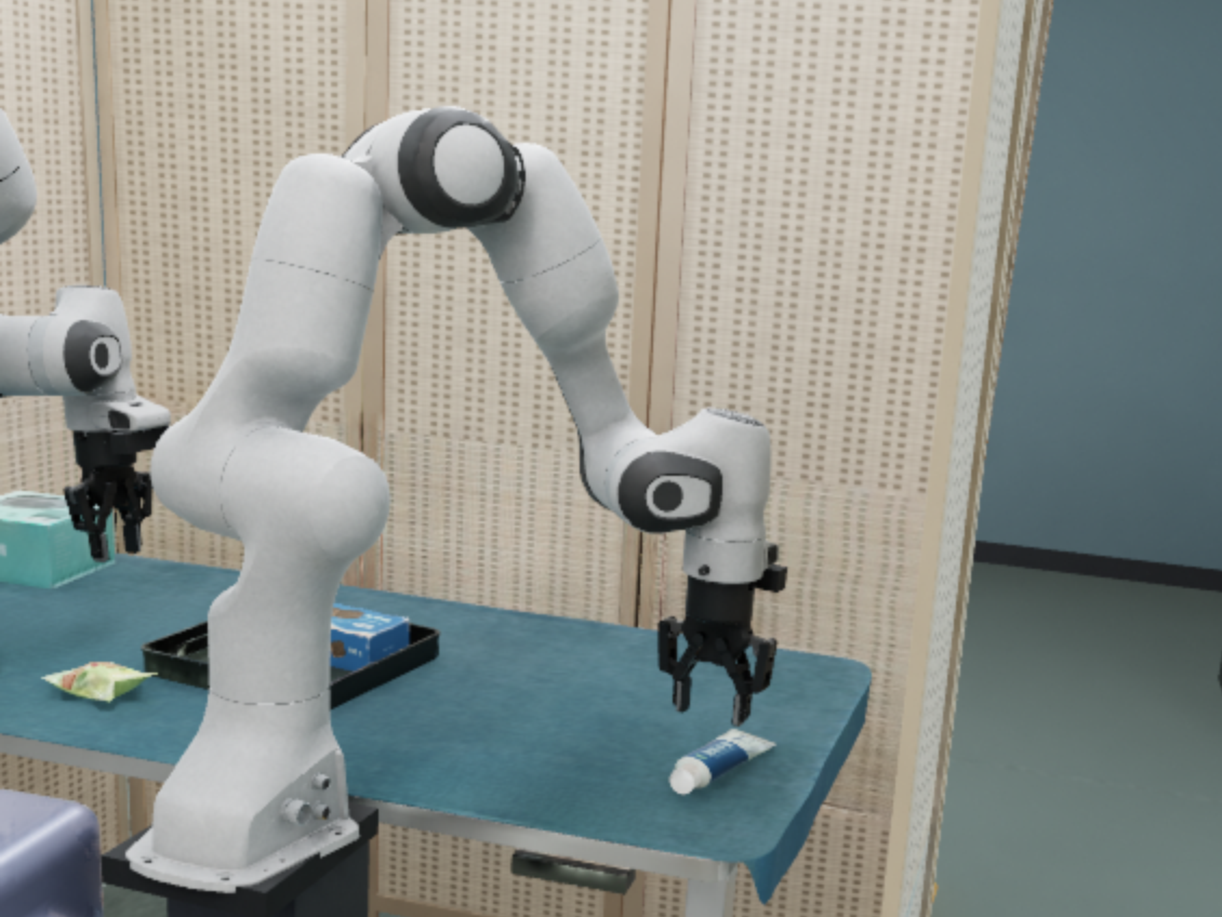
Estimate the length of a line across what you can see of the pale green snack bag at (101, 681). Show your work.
True size ≈ 11.5 cm
Edge pixels: (45, 681), (144, 681)
Apparent size = 144 - 45 = 99 px
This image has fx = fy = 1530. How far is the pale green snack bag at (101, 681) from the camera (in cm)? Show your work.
Depth = focal length * true size / apparent size = 1530 * 11.5 / 99 = 177.7 cm
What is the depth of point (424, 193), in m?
1.335
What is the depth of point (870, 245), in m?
2.286
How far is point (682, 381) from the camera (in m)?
2.405
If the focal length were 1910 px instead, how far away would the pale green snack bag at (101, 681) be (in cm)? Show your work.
Depth = focal length * true size / apparent size = 1910 * 11.5 / 99 = 221.9 cm
